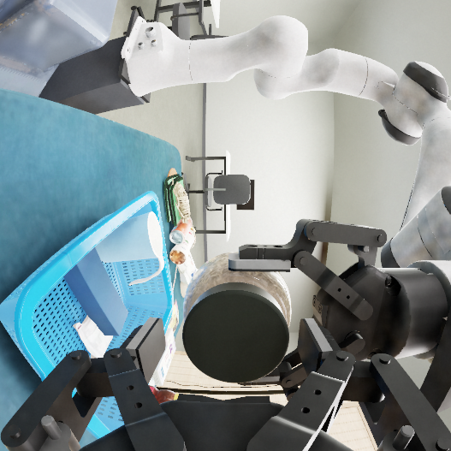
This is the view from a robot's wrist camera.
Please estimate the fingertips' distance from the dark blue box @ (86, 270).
26.0 cm
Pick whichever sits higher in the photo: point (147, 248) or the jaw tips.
point (147, 248)
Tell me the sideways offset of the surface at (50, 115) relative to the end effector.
left: 25.1 cm
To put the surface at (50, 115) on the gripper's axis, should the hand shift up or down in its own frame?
up
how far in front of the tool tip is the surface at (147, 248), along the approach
23.4 cm
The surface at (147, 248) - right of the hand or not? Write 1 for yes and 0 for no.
0
